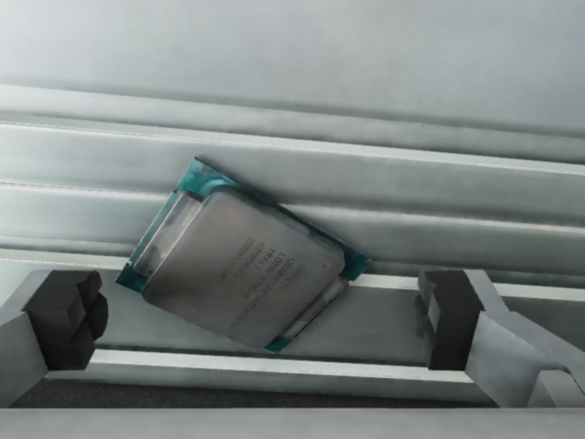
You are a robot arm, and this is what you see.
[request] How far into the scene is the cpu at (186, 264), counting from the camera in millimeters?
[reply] Roughly 117 mm.
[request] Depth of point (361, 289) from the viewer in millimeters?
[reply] Roughly 130 mm.
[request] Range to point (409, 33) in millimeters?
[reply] Roughly 91 mm.
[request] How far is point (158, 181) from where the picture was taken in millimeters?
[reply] Roughly 109 mm.
